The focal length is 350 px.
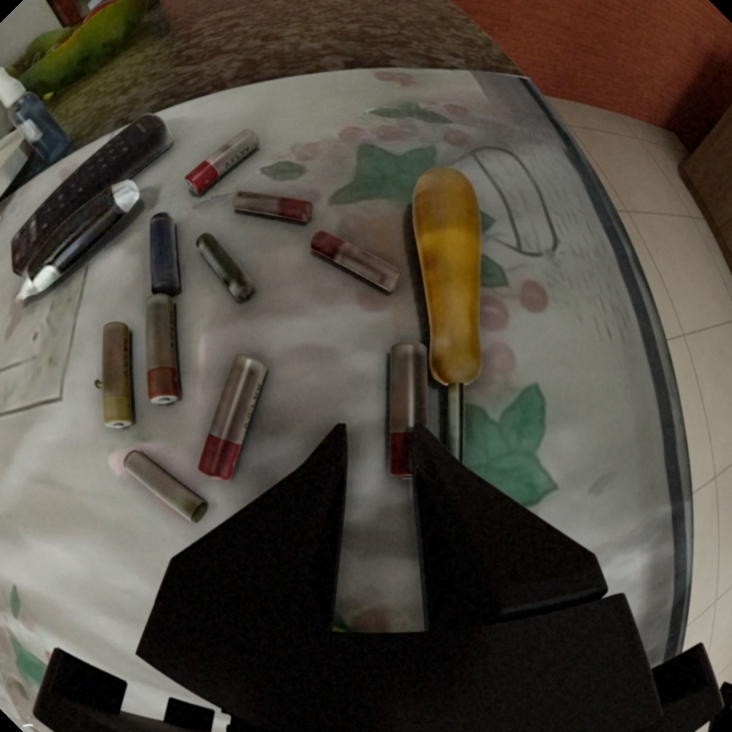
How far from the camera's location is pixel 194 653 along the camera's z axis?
2.9cm

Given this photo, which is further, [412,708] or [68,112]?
[68,112]

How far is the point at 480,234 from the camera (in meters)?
0.131

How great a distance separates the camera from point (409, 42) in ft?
0.724

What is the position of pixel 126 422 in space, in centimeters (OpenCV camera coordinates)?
(-10.7, 2.5, 12.7)

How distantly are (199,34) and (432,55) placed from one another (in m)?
0.317

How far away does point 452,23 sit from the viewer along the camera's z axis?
0.791ft

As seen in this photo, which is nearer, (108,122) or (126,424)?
(126,424)

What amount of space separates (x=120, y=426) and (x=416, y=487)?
0.129 metres

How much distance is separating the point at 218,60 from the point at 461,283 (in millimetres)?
344

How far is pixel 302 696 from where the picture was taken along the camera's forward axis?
0.027 m

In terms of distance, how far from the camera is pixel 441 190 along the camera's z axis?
0.418ft

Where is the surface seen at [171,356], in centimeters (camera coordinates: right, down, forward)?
(-8.4, -0.4, 13.3)

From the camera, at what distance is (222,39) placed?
0.244m

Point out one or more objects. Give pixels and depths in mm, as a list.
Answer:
- small blue bottle [48,138]: 179 mm
- yellow handled screwdriver [460,347]: 119 mm
- battery [120,407]: 126 mm

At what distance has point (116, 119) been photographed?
8.23 inches

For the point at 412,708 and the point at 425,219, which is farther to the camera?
the point at 425,219
